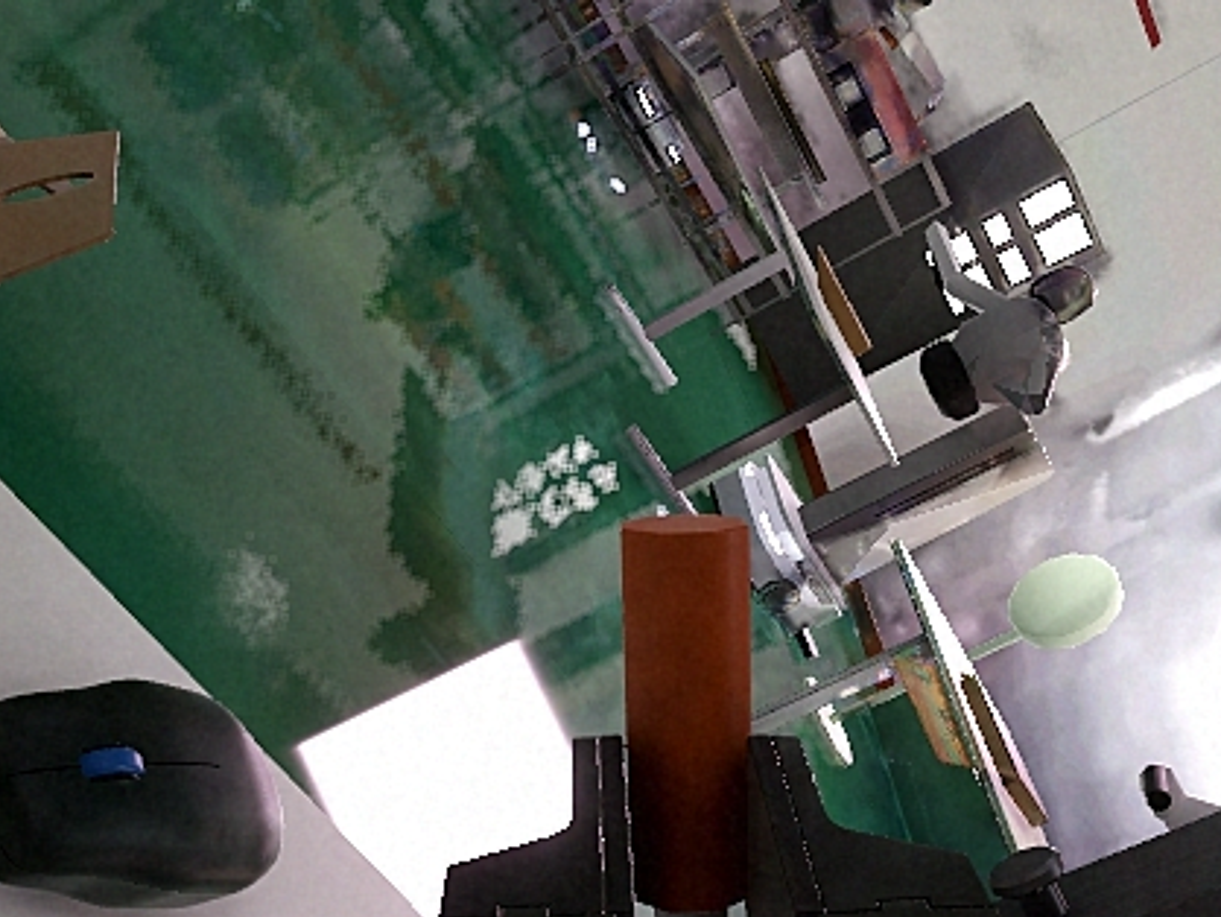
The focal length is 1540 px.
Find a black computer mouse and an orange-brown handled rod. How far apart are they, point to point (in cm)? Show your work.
Black computer mouse: at (36, 792), depth ≈ 35.4 cm
Orange-brown handled rod: at (682, 778), depth ≈ 15.7 cm
Offset in the image plane ≈ 13.9 cm
Depth offset = 35.4 - 15.7 = 19.7 cm
Straight-line distance = √(offset in the image plane² + depth offset²) = √(13.9² + 19.7²) = 24.1 cm
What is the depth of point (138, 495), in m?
2.048
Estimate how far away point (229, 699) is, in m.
2.023
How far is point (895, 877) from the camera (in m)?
0.131
